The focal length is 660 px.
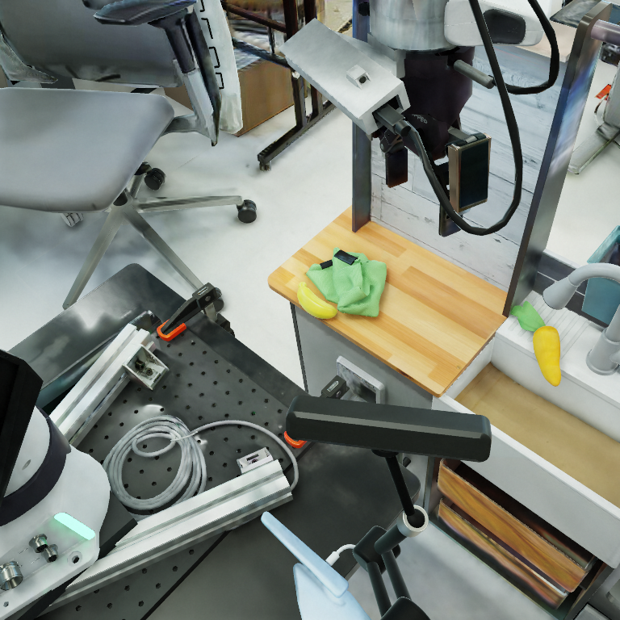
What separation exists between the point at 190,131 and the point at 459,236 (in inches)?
43.14

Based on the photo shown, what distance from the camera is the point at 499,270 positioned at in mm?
1149

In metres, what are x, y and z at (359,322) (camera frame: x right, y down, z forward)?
(0.087, 0.022, 1.155)

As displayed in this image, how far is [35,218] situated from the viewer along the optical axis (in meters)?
2.283

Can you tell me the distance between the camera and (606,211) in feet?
6.779

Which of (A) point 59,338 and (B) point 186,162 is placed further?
(B) point 186,162

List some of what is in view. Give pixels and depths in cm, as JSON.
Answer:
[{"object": "toy carrot", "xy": [547, 349], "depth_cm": 105.1}, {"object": "green towel", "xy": [352, 283], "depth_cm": 116.2}, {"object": "office chair", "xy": [52, 149], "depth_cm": 184.6}, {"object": "grey cable", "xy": [215, 425], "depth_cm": 87.7}, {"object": "gray faucet", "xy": [555, 297], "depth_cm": 96.8}, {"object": "yellow banana", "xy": [315, 302], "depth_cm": 115.1}]

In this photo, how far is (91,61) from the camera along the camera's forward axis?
2.049 metres

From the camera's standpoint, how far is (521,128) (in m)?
0.934

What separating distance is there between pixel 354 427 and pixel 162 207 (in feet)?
5.448

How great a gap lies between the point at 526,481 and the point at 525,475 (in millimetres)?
16

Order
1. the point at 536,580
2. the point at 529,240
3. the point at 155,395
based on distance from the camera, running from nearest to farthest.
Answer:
the point at 155,395 < the point at 529,240 < the point at 536,580

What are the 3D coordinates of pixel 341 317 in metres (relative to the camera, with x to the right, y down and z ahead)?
(0.055, 0.013, 1.165)

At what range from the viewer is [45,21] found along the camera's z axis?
1987 millimetres

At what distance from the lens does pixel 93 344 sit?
1.003 meters

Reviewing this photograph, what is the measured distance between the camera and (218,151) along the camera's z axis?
2.431 m

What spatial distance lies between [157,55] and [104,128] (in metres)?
0.285
